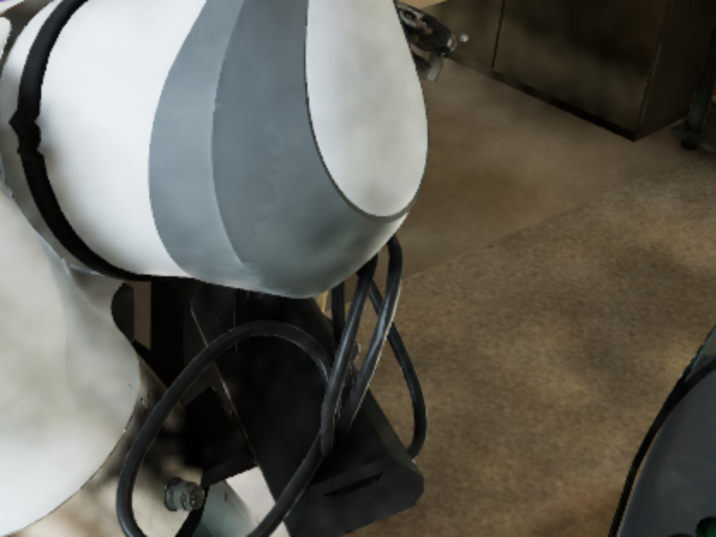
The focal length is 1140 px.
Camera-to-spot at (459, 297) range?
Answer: About 76.7 inches
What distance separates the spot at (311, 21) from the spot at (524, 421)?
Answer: About 56.4 inches
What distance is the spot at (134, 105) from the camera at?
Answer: About 12.6 inches
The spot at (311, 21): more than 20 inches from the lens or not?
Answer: No
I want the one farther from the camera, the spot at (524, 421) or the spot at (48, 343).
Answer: The spot at (524, 421)
